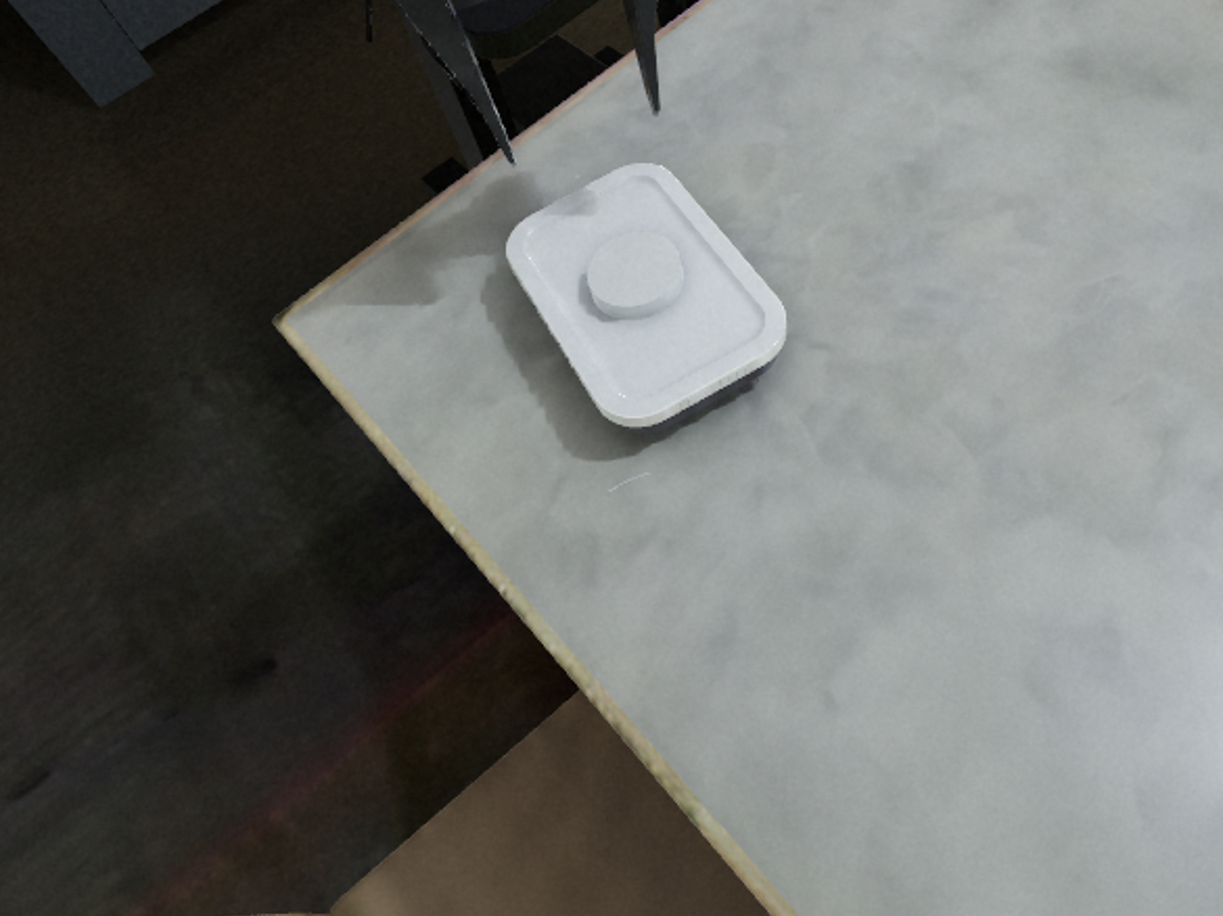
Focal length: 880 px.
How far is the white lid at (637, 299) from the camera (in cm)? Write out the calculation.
Physical size ≈ 10.6 cm
Endpoints: (560, 348), (730, 242)
Size in the image = √((730 - 560)² + (348 - 242)²) = 200 px
Depth = focal length · physical size / size in the image = 880 · 10.6 / 200 = 46.6 cm
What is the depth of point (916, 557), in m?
0.394
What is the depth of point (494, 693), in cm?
119.9
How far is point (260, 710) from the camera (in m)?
1.260
